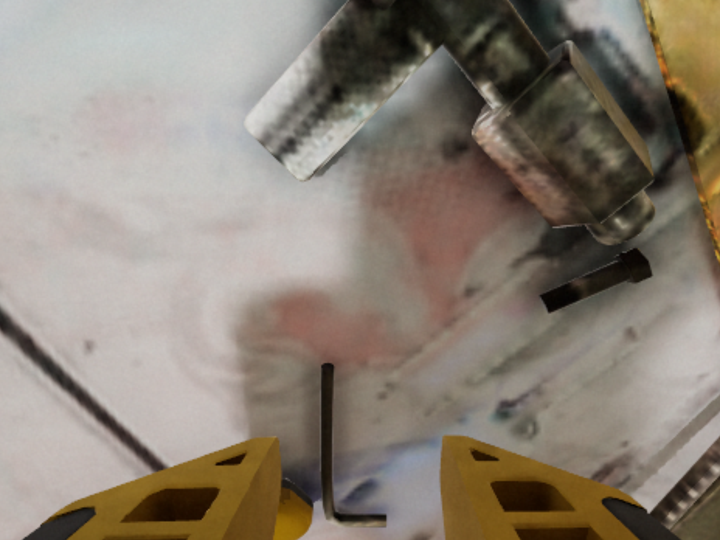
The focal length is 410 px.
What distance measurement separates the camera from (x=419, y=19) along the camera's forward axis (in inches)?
2.92

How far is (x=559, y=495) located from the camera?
2.50 inches

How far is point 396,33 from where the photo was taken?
0.247 ft

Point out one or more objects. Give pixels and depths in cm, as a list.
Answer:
- bolt (630, 273): 10.0 cm
- hex key (325, 391): 11.6 cm

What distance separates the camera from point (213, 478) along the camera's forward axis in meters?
0.070

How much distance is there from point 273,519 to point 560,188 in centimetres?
9.0

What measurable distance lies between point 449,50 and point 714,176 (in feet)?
0.255

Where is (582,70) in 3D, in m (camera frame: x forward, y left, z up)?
(0.073, -0.042, 0.038)

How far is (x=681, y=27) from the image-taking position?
84 mm

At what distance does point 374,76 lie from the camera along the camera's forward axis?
0.258ft

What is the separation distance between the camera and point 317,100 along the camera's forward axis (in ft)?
0.266

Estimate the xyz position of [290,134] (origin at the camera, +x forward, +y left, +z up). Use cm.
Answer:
(8.4, 1.4, 2.8)

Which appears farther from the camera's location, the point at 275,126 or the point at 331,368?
the point at 331,368

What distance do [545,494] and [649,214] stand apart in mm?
62

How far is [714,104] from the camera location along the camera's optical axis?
0.296 ft

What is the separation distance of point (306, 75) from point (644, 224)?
7.8 cm

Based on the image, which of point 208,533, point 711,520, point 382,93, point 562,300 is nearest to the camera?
point 208,533

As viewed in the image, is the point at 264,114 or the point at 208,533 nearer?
the point at 208,533
